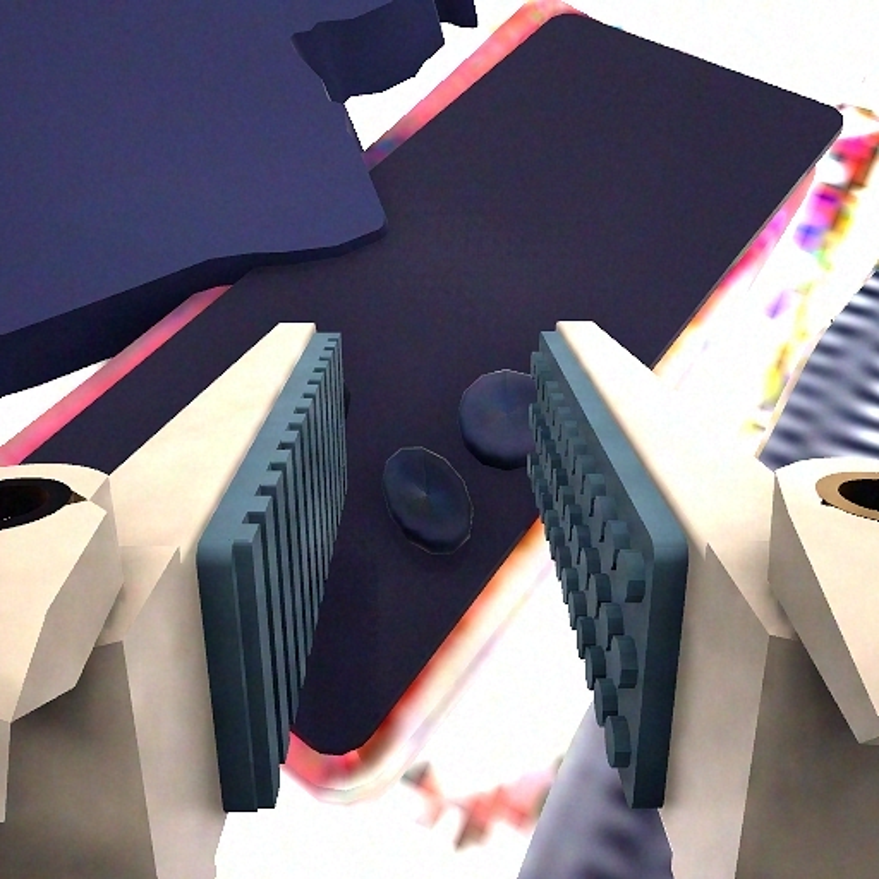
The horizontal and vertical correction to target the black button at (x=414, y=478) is 0.3 cm left and 1.4 cm down.
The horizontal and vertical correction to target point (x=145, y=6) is 5.5 cm left and 5.3 cm up.
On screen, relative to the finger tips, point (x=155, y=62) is higher.
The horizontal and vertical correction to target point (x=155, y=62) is 5.1 cm left and 4.2 cm up.
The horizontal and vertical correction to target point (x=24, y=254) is 6.5 cm left and 1.2 cm up.
